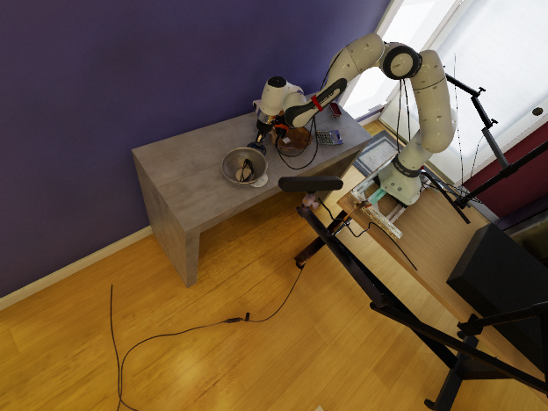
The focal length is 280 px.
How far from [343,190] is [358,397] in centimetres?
147.5

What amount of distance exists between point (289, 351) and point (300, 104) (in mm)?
1361

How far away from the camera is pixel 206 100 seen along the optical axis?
1.23 metres

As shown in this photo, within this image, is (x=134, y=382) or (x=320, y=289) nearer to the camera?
(x=134, y=382)

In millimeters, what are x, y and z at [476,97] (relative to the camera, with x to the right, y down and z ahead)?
(1083, -580, 1482)

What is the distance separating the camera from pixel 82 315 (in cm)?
146.6

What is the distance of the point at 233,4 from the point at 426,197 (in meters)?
1.23

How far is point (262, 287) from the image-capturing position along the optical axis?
1780 millimetres

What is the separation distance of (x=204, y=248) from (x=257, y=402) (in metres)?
0.91

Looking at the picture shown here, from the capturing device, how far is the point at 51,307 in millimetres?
1451

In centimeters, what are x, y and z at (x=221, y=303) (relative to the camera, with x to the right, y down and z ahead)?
(-31.4, 58.9, 167.1)

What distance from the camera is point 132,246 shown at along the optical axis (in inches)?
67.60

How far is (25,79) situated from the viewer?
0.75 metres

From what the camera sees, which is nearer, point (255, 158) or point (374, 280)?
point (255, 158)

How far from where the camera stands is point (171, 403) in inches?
53.83

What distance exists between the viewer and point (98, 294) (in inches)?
60.47

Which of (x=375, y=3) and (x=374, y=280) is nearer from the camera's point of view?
(x=375, y=3)
